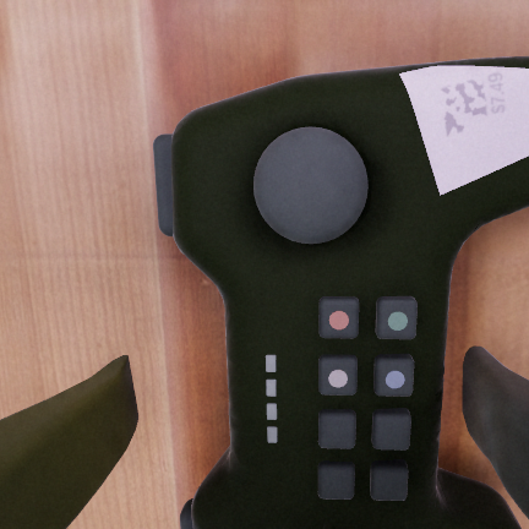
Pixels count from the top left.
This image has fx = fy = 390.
Q1. What's the forward offset of the point at (45, 112) from the fingertips along the tool axis?
[A] 1.7 cm
[B] 3.3 cm
[C] 6.5 cm
[D] 0.8 cm
A1. B

Q2. tcp to the point at (465, 25) along the approach axis, how far
[A] 1.5 cm
[B] 6.0 cm
[C] 2.9 cm
A2. C

Q3. What is the projected distance from the fingertips to the point at (137, 11) along the approach direction?
[A] 3.2 cm
[B] 2.2 cm
A3. A

Q4. Identify whether the point at (45, 112) is left or right of the gripper in the image.
[A] right
[B] left
A4. B

Q5. Is the target, the point at (137, 11), left or right of where the fingers are?
[A] left
[B] right
A5. A

Q6. Side of the point at (465, 25) with respect to the end effector: left or right?
[A] right
[B] left
A6. A

